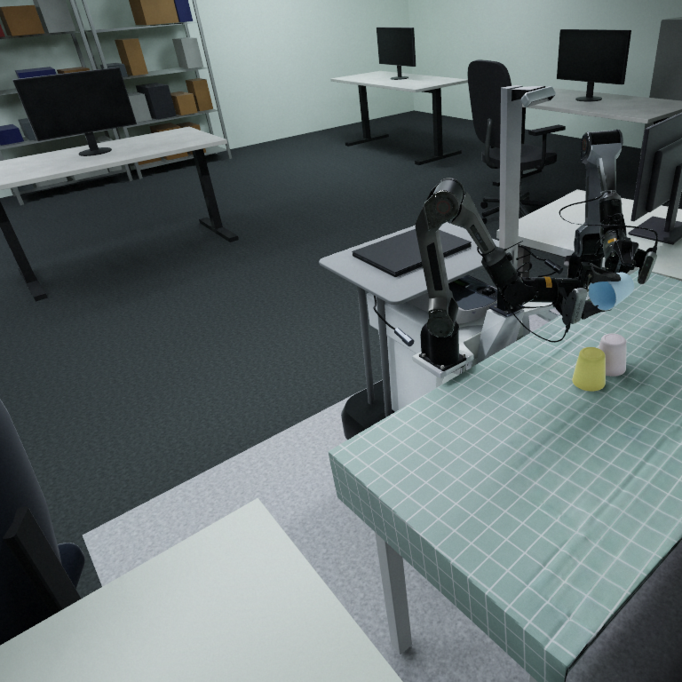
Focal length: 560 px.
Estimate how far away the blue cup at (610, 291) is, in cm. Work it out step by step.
Actual size ≈ 10.1 cm
Opposite edges: (589, 300), (633, 283)
Apparent size = √((633 - 589)² + (300 - 283)²) = 47 px
Distance from the camera = focal length · actual size / apparent size = 560 · 10.1 / 47 = 120.3 cm
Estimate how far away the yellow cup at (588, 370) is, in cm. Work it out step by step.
Actual size ≈ 10.0 cm
Opposite edges: (588, 347), (588, 390)
Apparent size = 390 - 347 = 43 px
Distance from the camera = focal length · actual size / apparent size = 560 · 10.0 / 43 = 130.2 cm
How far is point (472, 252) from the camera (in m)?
1.796
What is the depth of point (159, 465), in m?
2.204
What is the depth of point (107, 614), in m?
0.883
